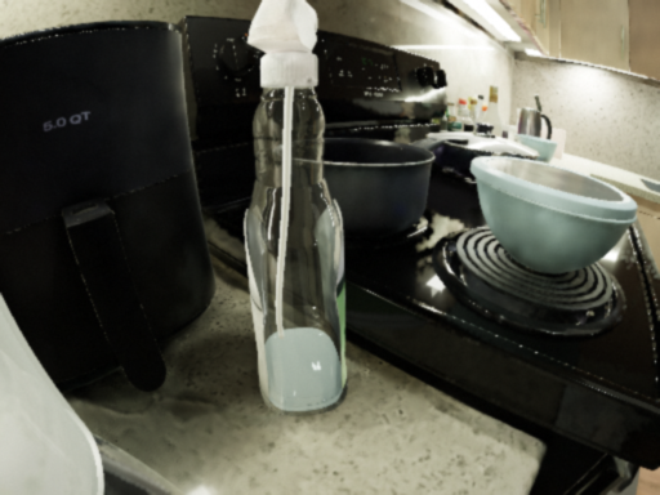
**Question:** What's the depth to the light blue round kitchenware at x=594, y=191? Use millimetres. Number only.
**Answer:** 244

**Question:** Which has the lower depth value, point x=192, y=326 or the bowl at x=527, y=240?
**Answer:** bowl at x=527, y=240

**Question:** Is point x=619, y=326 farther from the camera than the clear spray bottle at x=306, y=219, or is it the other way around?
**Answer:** point x=619, y=326

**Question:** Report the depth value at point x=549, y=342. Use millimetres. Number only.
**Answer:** 219

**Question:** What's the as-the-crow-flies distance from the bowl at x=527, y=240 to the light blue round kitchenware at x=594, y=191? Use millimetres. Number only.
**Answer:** 93

